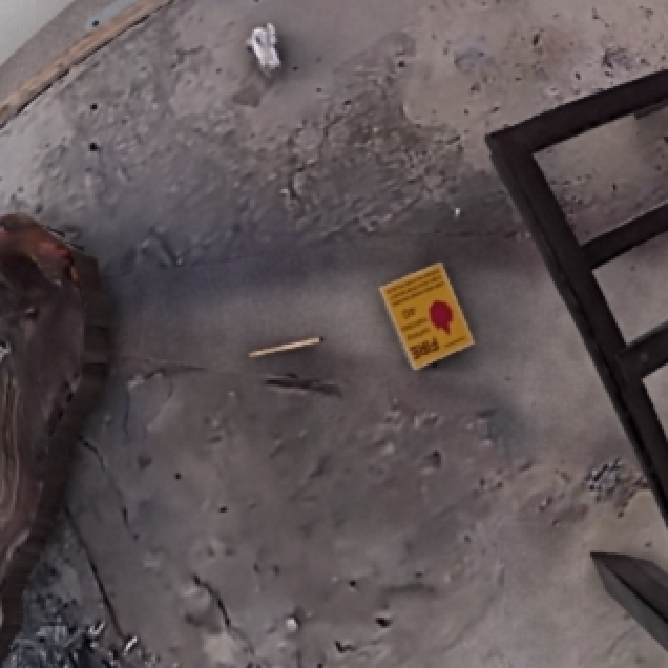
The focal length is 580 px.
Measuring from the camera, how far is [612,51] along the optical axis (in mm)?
326

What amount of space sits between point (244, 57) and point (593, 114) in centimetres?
22.0

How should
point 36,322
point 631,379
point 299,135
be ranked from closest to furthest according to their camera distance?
point 631,379 → point 36,322 → point 299,135

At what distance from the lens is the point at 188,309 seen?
32.5 centimetres

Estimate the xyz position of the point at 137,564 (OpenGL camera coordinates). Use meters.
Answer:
(-0.127, -0.131, -0.326)

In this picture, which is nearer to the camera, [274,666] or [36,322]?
[36,322]

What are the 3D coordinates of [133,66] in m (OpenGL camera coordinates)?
(-0.129, 0.163, -0.323)

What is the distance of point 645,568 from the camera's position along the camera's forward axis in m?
0.308

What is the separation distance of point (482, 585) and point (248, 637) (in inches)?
6.00

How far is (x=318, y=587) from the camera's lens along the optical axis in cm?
32.8

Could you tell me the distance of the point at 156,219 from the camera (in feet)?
1.064

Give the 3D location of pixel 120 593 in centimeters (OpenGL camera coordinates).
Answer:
(-14.2, -15.1, -32.6)

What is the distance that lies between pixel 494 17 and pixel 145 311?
270 mm

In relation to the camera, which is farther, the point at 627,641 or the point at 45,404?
the point at 627,641

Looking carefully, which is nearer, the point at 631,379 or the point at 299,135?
the point at 631,379

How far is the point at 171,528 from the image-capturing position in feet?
1.070

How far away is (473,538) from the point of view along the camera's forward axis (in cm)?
32.8

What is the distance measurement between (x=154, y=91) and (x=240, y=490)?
9.40 inches

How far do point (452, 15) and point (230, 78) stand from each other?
0.137 meters

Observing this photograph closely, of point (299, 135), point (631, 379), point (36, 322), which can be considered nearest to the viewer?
point (631, 379)

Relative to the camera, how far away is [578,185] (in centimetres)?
32.6

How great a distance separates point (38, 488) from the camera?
30.3 centimetres

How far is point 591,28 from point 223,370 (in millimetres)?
313
